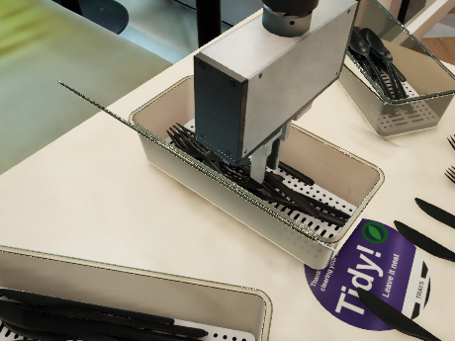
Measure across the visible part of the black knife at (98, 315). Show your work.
Real size ≈ 15.8 cm
Edges: (22, 303), (205, 334)
Size in pixels = √((205 − 22)² + (334 − 303)²) = 186 px
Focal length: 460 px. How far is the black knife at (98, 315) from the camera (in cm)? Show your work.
Distance = focal length × real size ÷ size in pixels = 460 × 15.8 ÷ 186 = 39.1 cm
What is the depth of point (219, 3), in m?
1.33
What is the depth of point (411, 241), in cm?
46.3
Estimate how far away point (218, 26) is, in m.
1.38
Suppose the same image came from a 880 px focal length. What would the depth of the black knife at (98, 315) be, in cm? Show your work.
Distance = focal length × real size ÷ size in pixels = 880 × 15.8 ÷ 186 = 74.8 cm
